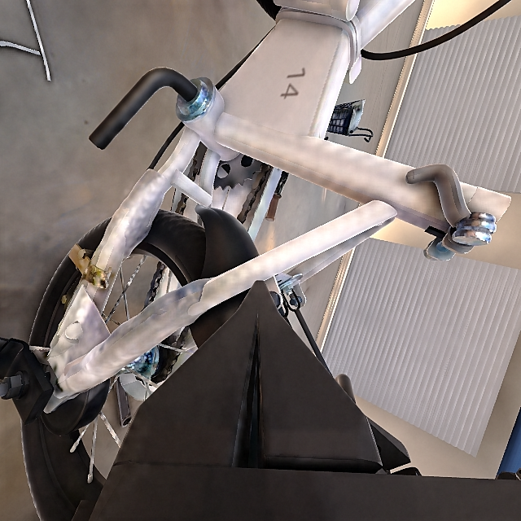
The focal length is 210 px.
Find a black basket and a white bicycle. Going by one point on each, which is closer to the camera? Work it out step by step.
Black basket: pixel (343, 115), depth ≈ 96.8 cm
White bicycle: pixel (68, 382), depth ≈ 15.8 cm
Compare the depths: 15.8 < 96.8
Closer to the camera: white bicycle
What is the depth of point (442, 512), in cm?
3.0
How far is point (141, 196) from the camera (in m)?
0.19
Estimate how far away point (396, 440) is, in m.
0.19
